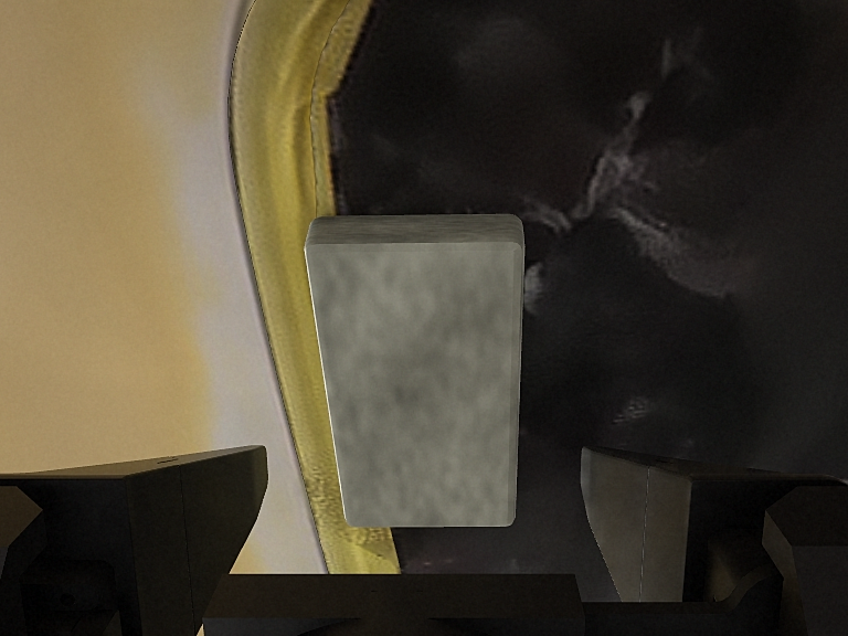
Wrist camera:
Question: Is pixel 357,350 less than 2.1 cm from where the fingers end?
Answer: nope

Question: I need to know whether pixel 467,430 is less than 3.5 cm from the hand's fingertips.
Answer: yep

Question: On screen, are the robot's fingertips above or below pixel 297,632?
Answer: above

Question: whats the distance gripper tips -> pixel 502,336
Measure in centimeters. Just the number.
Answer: 3.7

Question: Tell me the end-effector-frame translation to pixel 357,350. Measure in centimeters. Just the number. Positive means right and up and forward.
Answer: (-1.7, 2.5, 1.1)

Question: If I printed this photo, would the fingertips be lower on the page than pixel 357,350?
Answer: yep

